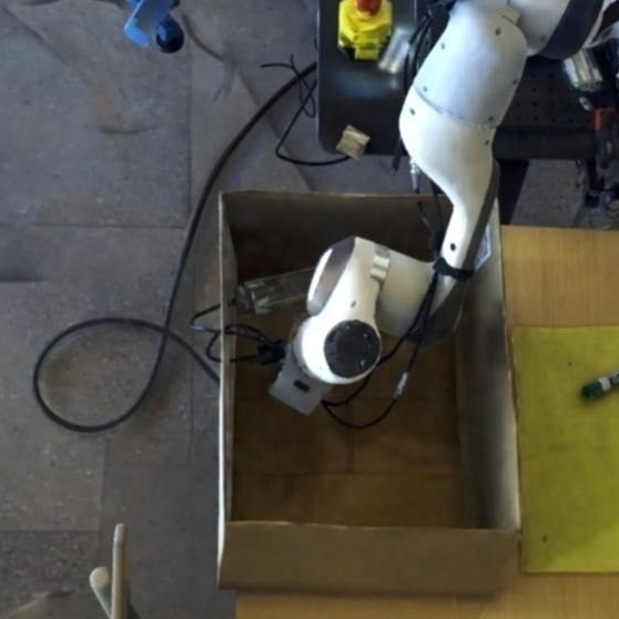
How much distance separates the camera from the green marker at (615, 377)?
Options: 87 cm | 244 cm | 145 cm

244 cm

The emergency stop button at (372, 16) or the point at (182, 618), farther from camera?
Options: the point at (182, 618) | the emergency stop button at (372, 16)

the point at (182, 618)

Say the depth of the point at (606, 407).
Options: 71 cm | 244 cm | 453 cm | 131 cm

244 cm

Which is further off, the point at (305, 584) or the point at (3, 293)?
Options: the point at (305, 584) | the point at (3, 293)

the point at (3, 293)

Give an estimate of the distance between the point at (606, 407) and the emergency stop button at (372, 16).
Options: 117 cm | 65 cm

65 cm

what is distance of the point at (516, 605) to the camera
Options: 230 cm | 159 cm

230 cm

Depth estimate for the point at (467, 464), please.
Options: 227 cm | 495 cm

227 cm

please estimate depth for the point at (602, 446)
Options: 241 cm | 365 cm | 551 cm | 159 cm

241 cm

